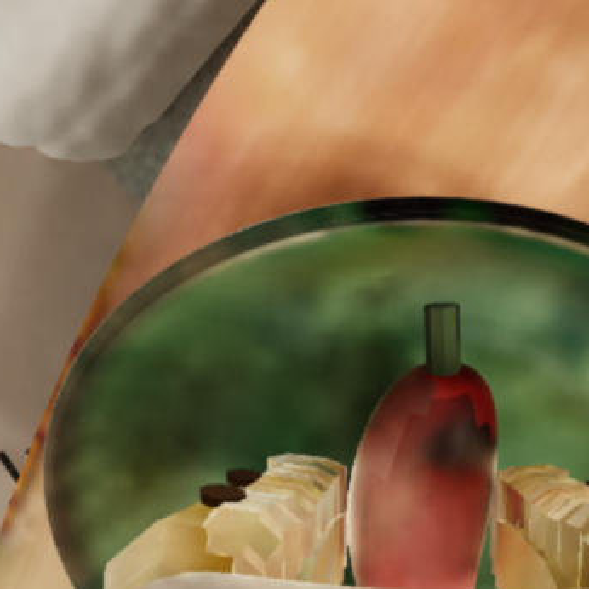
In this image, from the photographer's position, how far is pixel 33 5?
0.328m

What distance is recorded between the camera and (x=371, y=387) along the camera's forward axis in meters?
0.166

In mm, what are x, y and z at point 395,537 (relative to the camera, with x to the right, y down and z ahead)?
(21, 57, 127)

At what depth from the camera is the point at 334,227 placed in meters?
0.105

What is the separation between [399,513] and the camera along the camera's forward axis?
0.124 meters

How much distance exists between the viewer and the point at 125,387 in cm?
14.4

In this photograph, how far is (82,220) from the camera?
674mm

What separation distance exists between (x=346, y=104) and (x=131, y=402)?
100 millimetres

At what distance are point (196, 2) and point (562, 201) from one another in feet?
1.247

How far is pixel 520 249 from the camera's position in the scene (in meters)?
0.120

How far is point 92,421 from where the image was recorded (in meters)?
0.141

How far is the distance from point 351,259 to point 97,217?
0.594 meters

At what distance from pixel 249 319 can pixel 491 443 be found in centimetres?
6.8

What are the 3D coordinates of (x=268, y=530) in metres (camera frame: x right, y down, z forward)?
(-0.005, 0.034, 0.080)

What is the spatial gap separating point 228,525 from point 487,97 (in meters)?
0.126

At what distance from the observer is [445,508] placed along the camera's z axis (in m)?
0.122

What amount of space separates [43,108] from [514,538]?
1.413 ft

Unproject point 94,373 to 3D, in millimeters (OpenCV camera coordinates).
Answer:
(-46, 19, 127)
